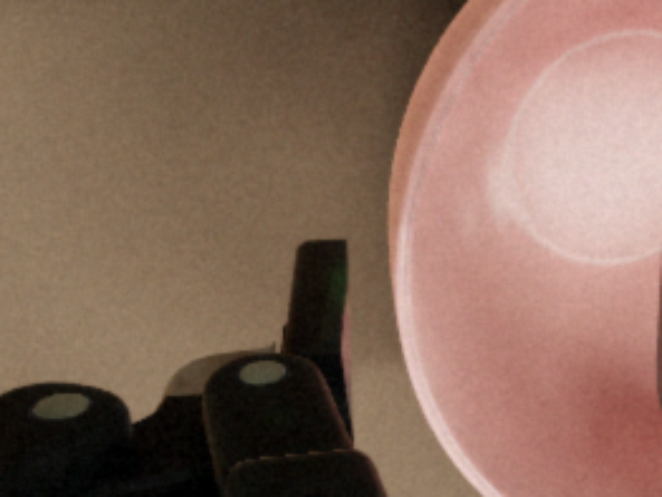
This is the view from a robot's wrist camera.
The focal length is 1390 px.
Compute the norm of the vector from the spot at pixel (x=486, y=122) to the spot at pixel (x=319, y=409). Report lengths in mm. About 135 mm.
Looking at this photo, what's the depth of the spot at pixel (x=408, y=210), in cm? Depth: 20.2 cm.
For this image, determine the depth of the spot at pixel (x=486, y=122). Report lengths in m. The depth is 0.253 m.
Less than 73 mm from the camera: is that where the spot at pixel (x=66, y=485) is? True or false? False.
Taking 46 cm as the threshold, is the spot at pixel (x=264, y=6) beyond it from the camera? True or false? False.
